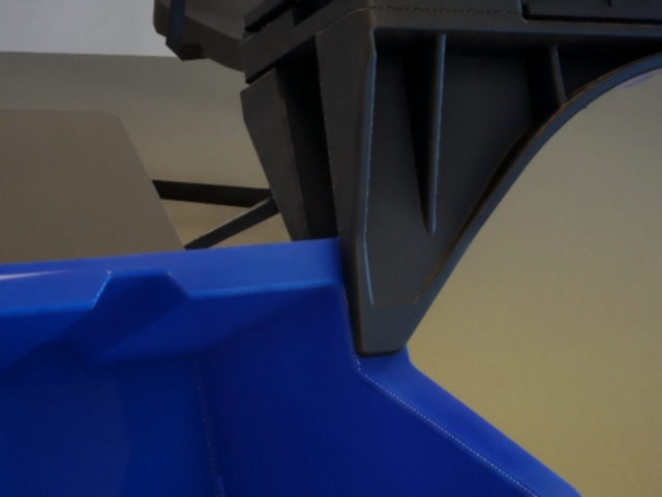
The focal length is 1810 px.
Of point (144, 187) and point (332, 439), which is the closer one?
point (332, 439)

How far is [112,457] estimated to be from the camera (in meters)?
0.468

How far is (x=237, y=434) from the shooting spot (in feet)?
1.556

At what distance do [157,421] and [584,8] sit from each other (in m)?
0.154

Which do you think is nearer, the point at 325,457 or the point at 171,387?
the point at 325,457

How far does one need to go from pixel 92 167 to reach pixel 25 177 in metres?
0.067

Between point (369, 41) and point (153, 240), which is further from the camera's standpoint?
point (153, 240)

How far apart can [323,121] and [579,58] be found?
73 millimetres

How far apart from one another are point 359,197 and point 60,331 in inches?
3.28

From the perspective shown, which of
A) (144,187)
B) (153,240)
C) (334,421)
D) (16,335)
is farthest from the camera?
(144,187)

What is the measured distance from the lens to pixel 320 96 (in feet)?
1.527

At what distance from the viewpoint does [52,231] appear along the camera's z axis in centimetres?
140.2

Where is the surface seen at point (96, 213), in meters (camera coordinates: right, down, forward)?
(-0.187, -0.028, 1.449)

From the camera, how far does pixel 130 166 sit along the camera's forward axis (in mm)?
1568

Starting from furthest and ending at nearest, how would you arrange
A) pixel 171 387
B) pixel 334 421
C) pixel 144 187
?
pixel 144 187 → pixel 171 387 → pixel 334 421

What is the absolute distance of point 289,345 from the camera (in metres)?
0.454

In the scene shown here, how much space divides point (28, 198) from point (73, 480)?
102.5 cm

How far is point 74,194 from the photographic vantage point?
148.7 cm

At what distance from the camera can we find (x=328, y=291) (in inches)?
17.27

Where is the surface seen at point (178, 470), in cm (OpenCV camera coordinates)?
(-4.0, 5.8, 47.7)

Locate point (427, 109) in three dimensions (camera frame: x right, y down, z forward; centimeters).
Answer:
(2.4, -3.4, 44.3)

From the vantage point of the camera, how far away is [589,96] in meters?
0.462

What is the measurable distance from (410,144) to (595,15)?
0.062m
